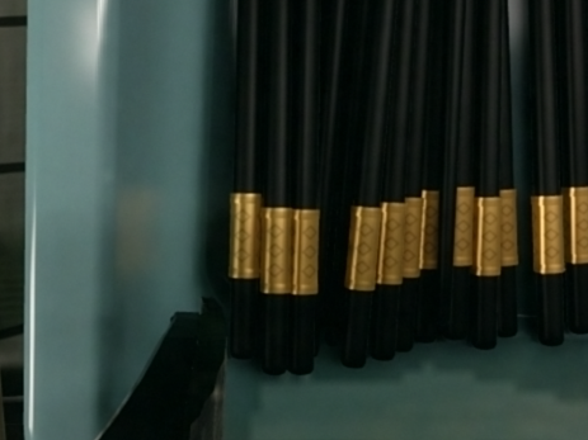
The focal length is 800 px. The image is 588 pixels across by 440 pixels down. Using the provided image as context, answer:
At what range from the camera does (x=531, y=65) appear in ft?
0.700

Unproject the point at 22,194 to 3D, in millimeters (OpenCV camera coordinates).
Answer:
(-75, -7, 214)

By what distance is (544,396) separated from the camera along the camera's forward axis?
0.633 feet

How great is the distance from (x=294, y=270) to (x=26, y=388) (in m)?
0.076

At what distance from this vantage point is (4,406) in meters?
0.203

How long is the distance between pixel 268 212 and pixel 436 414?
59mm

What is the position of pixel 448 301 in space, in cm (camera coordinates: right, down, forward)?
(3.8, 2.0, 20.5)

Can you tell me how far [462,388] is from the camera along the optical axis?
19.3 cm

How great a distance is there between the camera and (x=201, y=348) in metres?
0.101

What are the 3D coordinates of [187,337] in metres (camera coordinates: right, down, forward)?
(-0.014, 0.015, 0.103)

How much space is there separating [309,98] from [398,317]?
61 mm

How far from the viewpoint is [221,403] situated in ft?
0.328

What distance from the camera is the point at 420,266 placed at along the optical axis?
209 mm

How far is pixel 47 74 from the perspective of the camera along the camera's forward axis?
0.411ft

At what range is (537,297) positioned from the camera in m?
0.219

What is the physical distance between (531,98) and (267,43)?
0.074 meters

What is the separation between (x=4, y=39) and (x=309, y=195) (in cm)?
9.5
